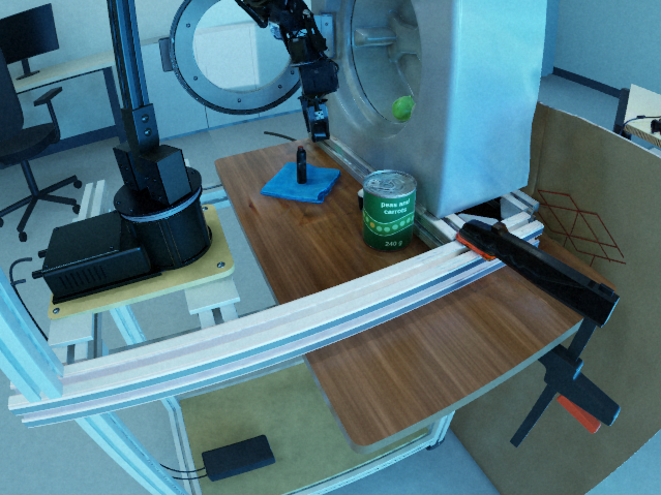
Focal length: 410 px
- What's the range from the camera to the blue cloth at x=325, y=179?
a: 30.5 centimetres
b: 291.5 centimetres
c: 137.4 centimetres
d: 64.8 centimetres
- d
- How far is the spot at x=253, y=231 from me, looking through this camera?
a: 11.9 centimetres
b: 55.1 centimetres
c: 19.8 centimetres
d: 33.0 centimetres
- b
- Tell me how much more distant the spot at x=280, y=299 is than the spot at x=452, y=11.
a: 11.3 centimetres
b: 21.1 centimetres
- a
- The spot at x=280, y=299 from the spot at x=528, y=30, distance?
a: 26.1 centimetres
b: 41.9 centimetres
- b
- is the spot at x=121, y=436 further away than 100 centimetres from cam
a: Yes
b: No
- b
